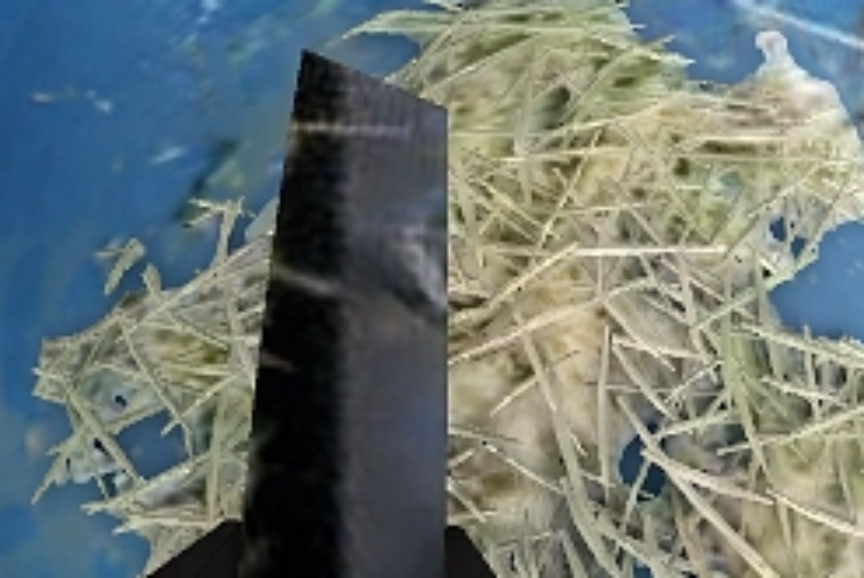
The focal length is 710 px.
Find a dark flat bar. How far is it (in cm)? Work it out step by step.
Position in the image: (348, 310)
Opposite edges: (255, 388), (447, 391)
Span in the image = sqrt((447 - 255)^2 + (391 - 388)^2) = 192 px
Actual span: about 3.1 cm
Depth = focal length * actual span / span in the image = 710 * 3.1 / 192 = 11.5 cm
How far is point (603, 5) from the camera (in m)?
0.261
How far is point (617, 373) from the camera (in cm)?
20.1
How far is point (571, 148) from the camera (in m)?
0.230
